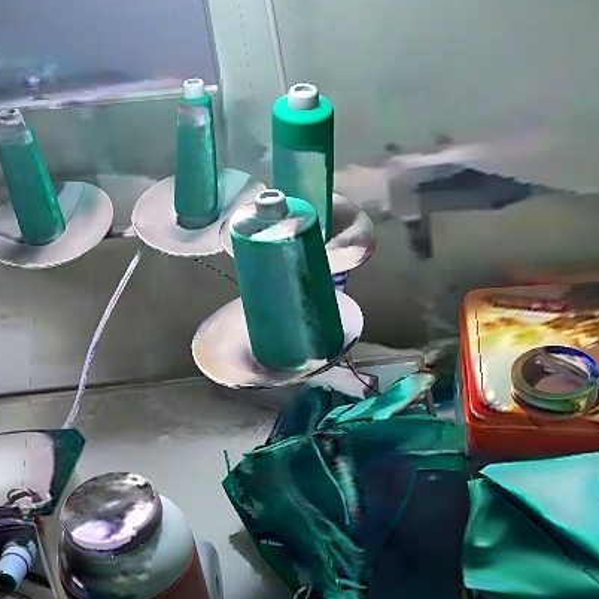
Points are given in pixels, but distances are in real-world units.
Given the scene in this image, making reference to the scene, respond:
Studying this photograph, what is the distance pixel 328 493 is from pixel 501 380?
0.612ft

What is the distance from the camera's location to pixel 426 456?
1.000 metres

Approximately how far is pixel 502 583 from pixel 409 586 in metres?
0.080

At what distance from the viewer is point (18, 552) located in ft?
2.484

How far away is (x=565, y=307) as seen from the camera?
1072mm

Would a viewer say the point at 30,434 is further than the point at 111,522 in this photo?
Yes

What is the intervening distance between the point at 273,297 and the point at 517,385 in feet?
0.964

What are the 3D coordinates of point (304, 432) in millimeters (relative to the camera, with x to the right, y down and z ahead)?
(5, 124, 1045)

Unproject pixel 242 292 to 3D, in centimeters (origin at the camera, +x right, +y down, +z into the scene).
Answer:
(-3.9, -0.5, 77.0)

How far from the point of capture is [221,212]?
1.020 meters

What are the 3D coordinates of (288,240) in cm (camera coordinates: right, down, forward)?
(-0.7, -3.8, 73.0)

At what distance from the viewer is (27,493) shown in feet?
2.586

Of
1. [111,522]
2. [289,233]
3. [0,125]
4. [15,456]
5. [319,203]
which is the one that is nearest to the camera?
[111,522]

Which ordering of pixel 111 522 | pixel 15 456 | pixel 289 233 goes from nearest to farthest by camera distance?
pixel 111 522
pixel 289 233
pixel 15 456

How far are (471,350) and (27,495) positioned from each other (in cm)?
43.9

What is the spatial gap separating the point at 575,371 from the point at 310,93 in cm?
34.9

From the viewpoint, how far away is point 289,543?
0.945 metres

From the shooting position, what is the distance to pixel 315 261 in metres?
0.749

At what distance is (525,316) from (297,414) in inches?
9.26

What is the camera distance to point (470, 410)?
98.3 centimetres

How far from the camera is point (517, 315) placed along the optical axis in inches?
42.20
